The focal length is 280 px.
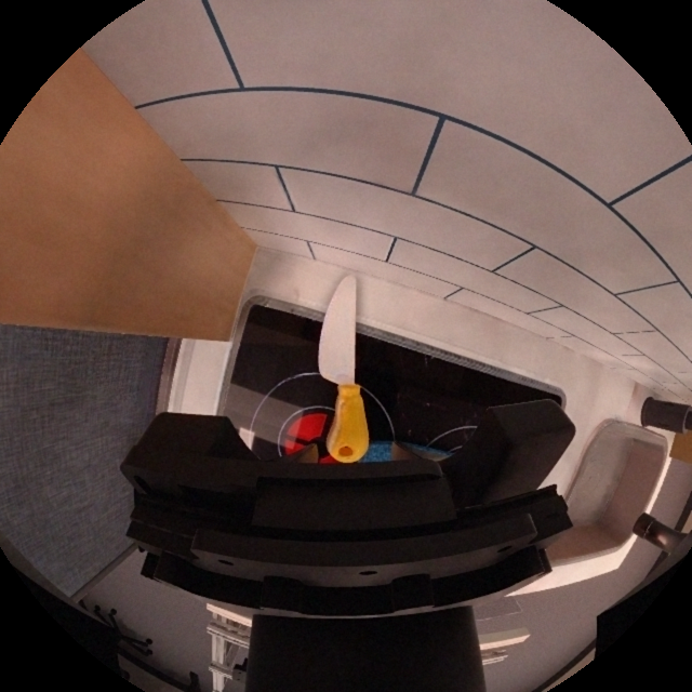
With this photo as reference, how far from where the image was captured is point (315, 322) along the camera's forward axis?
18.8 centimetres

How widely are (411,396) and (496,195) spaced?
0.145 meters

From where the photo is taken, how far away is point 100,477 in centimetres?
18.4

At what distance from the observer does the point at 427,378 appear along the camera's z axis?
18.6cm

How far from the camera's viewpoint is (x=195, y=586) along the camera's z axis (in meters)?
0.030

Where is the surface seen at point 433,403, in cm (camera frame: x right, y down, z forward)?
(6.1, 4.1, 18.5)

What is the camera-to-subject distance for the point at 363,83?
0.131 ft

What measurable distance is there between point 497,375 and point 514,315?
47 millimetres

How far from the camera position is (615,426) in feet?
0.583

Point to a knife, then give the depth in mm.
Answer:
(355, 436), 168 mm

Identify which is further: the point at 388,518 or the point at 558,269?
the point at 558,269

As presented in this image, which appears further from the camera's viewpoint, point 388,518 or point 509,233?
point 509,233

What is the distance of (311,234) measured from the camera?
14.4 centimetres

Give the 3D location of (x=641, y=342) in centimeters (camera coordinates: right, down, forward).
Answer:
(18.4, -0.2, 10.0)

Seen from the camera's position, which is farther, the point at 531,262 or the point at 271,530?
the point at 531,262

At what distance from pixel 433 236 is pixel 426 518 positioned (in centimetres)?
10.5

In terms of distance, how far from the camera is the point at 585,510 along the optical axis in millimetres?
243

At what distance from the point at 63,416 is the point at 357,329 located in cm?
26.0
